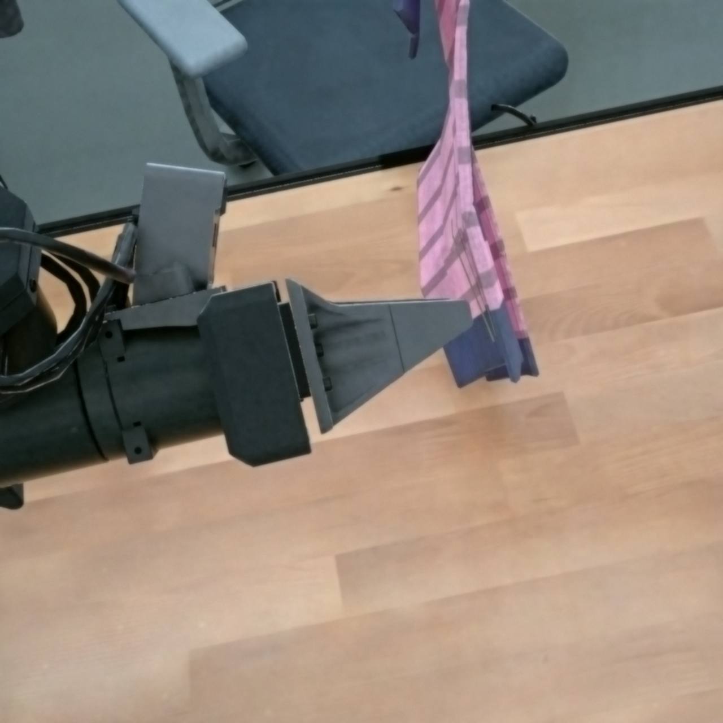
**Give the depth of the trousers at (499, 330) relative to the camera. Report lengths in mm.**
430

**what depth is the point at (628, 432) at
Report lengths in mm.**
701

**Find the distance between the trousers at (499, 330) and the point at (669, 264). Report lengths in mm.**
393

